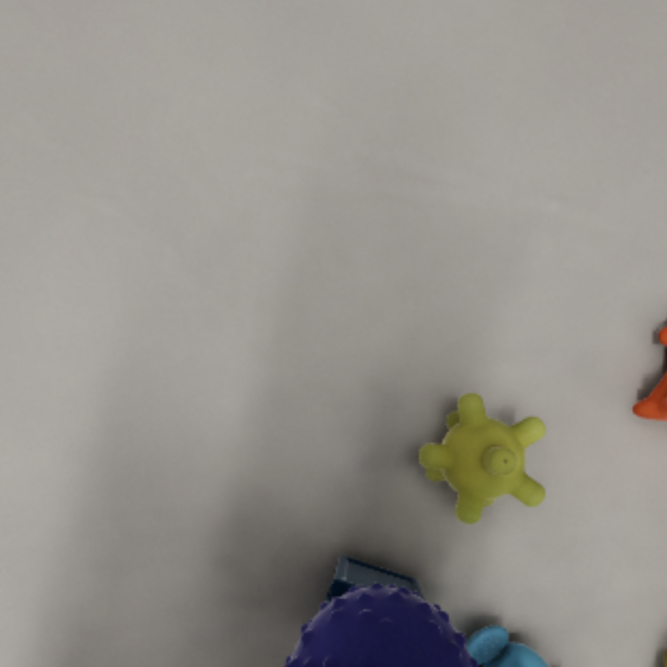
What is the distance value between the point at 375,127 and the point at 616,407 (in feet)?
0.821

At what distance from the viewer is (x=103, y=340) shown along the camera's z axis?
0.300 m

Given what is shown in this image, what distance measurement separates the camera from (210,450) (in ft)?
0.885

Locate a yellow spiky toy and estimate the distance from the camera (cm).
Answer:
[469, 456], 20.5 cm

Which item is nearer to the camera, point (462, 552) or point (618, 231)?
point (462, 552)

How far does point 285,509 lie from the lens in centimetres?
25.2

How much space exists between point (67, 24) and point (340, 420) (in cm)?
33.1

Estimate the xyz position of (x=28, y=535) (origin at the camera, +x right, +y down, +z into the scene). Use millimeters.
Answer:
(-199, 145, 263)

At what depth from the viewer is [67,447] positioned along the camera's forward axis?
0.279 m

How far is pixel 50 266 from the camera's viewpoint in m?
0.319

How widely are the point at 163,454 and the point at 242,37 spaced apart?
0.290 m

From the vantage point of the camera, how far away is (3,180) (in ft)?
1.119

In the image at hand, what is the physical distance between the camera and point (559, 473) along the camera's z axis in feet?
0.795

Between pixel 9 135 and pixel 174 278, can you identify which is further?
pixel 9 135

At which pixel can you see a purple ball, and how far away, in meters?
[388,653], 0.121 meters

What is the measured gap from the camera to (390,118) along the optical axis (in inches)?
12.96

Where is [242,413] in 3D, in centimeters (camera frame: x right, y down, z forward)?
(-5.7, 6.6, 27.5)

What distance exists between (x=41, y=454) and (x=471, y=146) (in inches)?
14.02

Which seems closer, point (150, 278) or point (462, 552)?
point (462, 552)
